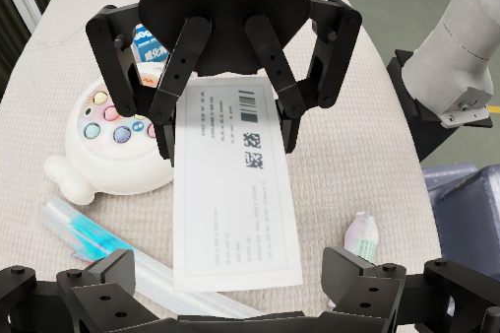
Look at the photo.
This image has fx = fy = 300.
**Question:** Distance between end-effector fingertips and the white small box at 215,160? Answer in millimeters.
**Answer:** 58 mm

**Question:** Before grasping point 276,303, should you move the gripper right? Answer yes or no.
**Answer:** yes

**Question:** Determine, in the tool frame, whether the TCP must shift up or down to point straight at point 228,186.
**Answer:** up

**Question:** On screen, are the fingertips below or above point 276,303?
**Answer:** above

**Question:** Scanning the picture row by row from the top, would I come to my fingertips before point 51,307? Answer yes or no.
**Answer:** yes

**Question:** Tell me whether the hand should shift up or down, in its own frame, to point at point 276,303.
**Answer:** down

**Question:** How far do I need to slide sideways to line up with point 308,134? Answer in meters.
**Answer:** right 0.129 m

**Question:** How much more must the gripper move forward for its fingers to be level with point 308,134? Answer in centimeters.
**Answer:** 28.1 cm

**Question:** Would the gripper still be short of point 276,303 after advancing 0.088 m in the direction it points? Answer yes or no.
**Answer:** yes

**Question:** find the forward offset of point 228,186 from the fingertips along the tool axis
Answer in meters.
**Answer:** 0.020 m

